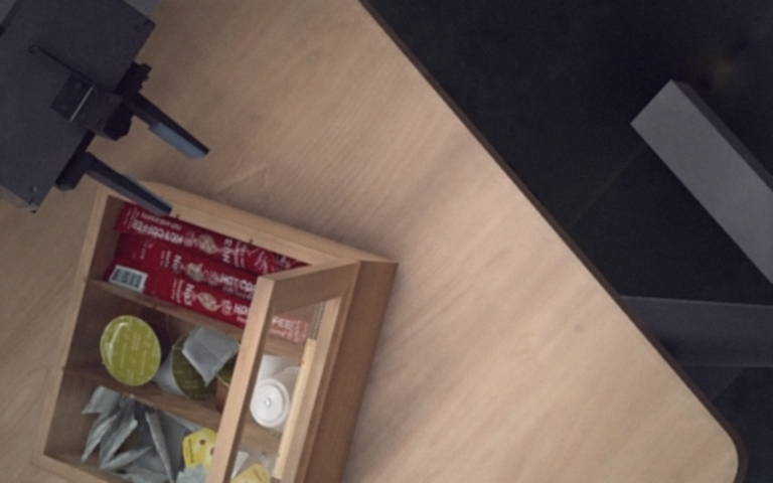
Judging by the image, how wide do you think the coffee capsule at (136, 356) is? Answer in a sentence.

Width-wise, the coffee capsule at (136, 356) comes in at 0.05 m.

